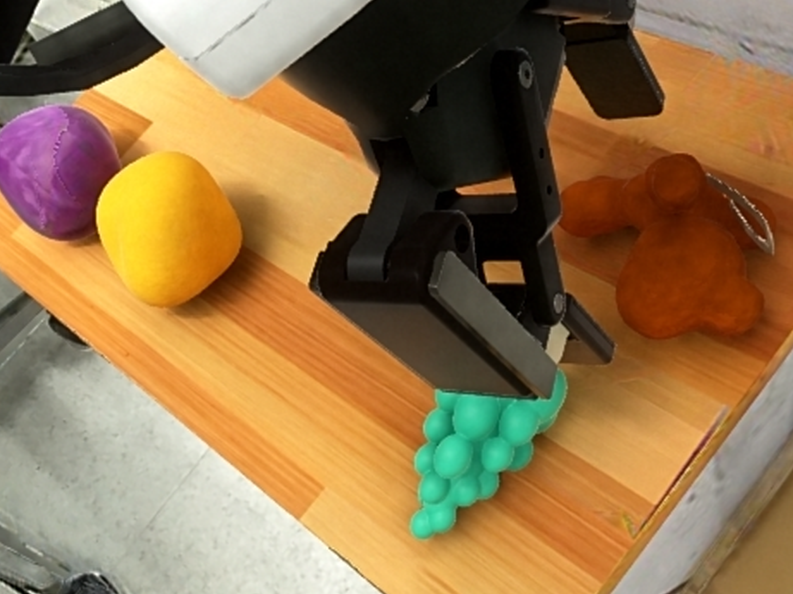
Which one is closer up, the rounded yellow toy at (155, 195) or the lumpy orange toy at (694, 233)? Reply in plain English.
The lumpy orange toy sits closer.
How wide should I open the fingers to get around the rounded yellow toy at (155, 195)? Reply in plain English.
My estimate is 2.2 inches.
